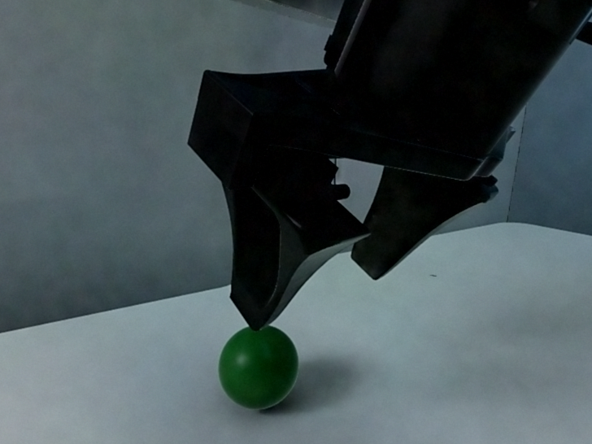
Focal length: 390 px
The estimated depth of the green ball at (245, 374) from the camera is 184 millimeters.
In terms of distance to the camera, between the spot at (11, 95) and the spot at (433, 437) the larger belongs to the spot at (11, 95).
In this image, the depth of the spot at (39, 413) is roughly 199 millimeters.
